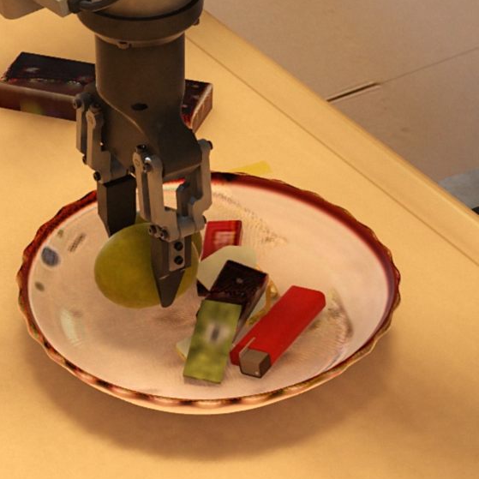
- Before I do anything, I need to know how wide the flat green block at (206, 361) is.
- roughly 24mm
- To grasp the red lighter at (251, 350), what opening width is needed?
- roughly 25mm
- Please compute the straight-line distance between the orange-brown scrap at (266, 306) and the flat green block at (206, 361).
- roughly 54mm
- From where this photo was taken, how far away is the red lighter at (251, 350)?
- roughly 1041mm
